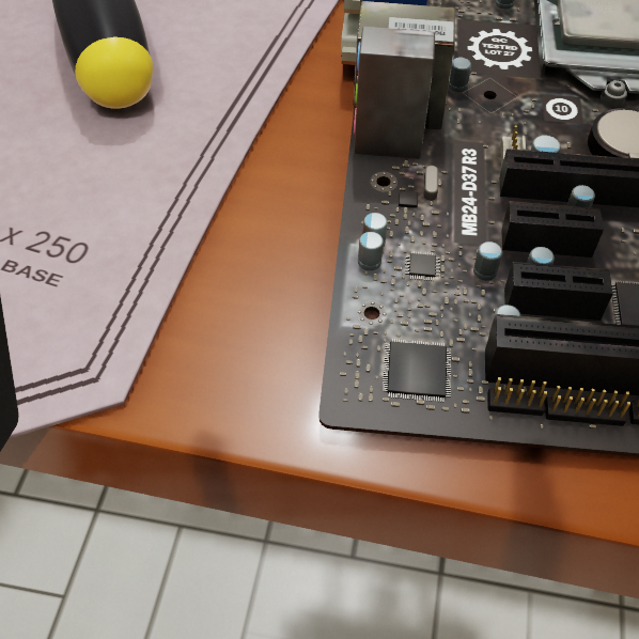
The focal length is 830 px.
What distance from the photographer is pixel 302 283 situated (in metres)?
0.217

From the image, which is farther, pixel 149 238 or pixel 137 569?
pixel 137 569

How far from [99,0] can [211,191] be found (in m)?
0.067

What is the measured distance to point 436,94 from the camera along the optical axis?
0.235 m

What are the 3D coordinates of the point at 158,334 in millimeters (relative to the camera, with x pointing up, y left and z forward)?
(-4, 40, 208)

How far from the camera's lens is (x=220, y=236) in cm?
22.7

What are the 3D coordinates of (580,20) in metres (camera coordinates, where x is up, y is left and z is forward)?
(0.097, -0.085, 0.265)

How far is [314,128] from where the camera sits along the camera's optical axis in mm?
252

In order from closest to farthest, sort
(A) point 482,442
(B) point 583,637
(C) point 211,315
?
(A) point 482,442, (C) point 211,315, (B) point 583,637

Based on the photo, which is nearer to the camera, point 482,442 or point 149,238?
point 482,442

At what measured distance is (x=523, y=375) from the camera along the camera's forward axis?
191mm

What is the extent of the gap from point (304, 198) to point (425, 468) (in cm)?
8.8

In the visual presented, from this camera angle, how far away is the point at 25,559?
94.1 cm

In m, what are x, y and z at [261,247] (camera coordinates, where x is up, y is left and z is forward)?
(0.020, 0.016, 0.224)

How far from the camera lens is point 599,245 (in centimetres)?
22.0

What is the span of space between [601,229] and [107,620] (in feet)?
2.724

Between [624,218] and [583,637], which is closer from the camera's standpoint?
[624,218]

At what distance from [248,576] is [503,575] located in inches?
11.22

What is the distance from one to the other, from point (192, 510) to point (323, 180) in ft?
2.607

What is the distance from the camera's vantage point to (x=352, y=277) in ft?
0.698

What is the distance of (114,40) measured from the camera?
234mm

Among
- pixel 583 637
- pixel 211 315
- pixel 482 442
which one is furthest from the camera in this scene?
pixel 583 637

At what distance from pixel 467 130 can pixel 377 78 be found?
0.042 metres
